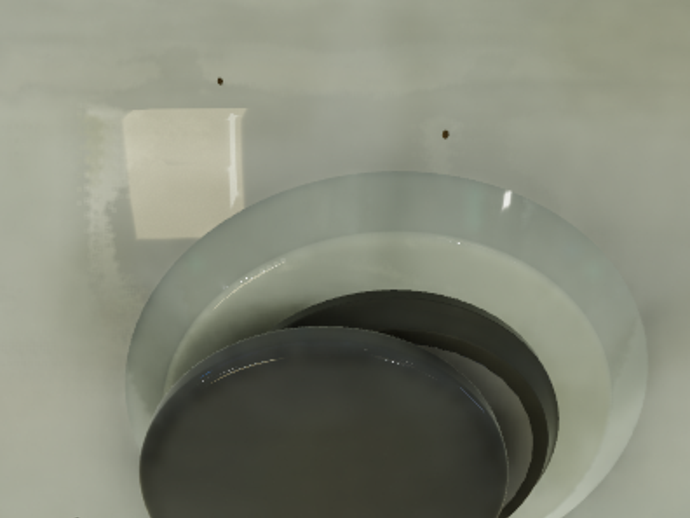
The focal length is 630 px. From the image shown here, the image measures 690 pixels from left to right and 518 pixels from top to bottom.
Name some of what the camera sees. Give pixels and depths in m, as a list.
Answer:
- dark grey disc (365, 429): 0.114 m

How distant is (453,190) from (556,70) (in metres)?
0.03

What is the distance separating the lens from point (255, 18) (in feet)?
0.30

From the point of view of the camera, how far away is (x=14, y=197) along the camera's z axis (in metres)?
0.11

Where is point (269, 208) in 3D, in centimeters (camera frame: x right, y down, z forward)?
(-1.4, -0.9, 11.4)

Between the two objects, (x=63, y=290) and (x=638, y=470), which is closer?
(x=63, y=290)

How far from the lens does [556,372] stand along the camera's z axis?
0.13 meters

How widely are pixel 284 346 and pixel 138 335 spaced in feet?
0.12

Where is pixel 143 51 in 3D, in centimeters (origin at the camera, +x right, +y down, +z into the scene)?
(-3.2, -3.3, 9.8)

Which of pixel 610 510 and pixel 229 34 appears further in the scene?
pixel 610 510

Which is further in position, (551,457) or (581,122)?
(551,457)

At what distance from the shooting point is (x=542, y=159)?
0.11 meters

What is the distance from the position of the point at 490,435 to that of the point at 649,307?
43mm

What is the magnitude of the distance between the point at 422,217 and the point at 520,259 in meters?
0.02

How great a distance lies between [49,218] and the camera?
0.12m

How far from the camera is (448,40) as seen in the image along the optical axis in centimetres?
9.7

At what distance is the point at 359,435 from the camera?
114mm

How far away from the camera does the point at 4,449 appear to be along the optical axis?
0.14 meters
